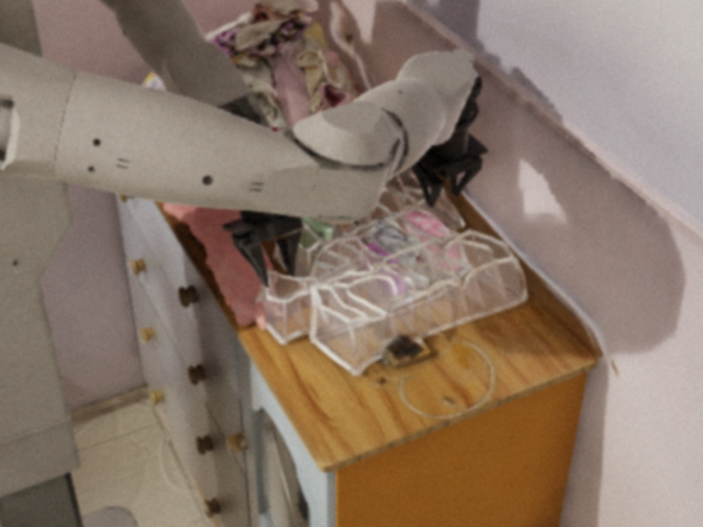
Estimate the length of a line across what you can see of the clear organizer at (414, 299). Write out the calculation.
Actual size ~ 33.8 cm
Edge pixels: (312, 339), (518, 262)
Apparent size = sqrt((518 - 312)**2 + (339 - 262)**2) = 220 px
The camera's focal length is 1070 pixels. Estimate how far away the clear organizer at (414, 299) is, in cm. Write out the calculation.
Distance from the camera = focal length * actual size / apparent size = 1070 * 33.8 / 220 = 164.4 cm
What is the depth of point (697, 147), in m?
1.269
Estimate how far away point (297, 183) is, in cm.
109.5
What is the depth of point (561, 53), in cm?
146.4
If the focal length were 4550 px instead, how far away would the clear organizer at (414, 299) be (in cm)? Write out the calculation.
Distance from the camera = focal length * actual size / apparent size = 4550 * 33.8 / 220 = 699.0 cm
